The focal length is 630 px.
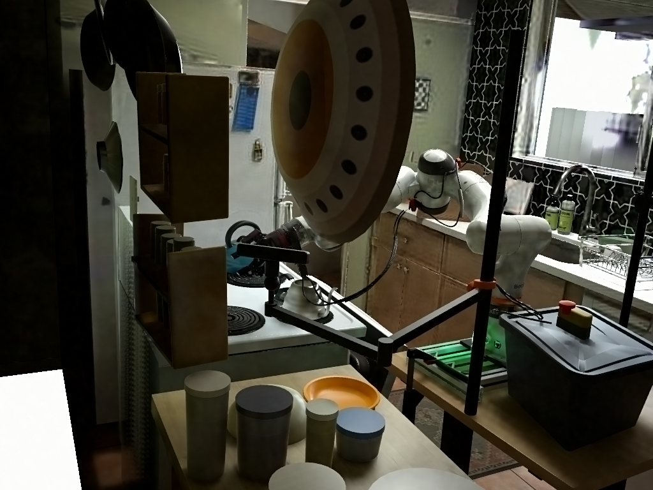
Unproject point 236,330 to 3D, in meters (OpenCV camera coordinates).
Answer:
(-0.279, 0.267, 1.967)

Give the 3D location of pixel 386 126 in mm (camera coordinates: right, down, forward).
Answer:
(48, -95, 507)

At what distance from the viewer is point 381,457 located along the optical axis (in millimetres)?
1297

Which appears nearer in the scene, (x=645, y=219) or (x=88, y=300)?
(x=645, y=219)

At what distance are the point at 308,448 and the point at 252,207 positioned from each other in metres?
1.651

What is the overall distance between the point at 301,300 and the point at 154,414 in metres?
0.639

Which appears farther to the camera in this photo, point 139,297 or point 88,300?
point 88,300

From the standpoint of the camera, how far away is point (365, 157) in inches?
20.67

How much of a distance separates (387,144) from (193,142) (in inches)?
26.13

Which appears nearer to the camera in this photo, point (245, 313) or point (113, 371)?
point (245, 313)

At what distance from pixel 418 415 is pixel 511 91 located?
7.357 ft

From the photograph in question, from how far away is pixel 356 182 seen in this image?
54.0cm

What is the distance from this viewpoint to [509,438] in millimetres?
1430

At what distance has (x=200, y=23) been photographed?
331.9cm

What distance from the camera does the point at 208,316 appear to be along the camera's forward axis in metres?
1.199

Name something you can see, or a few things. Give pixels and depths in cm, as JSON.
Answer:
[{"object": "dish rack", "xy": [581, 242], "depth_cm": 263.9}]

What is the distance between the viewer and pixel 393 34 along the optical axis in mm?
502

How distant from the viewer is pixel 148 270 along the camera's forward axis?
1317 millimetres
